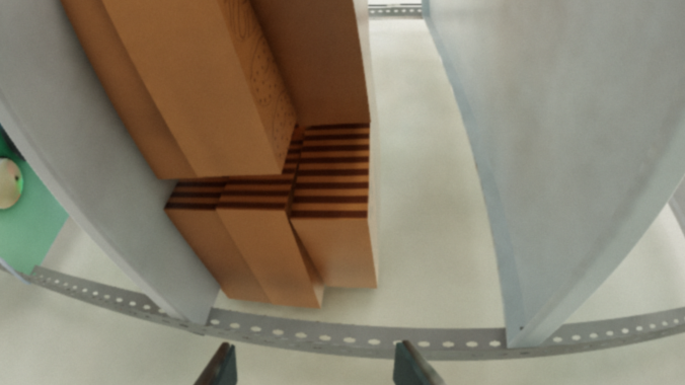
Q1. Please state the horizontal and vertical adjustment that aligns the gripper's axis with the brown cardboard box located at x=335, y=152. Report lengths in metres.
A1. right 0.022 m; up 0.118 m

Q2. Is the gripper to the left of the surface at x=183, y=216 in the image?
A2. no

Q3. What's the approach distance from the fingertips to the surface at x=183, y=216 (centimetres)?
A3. roughly 14.4 cm

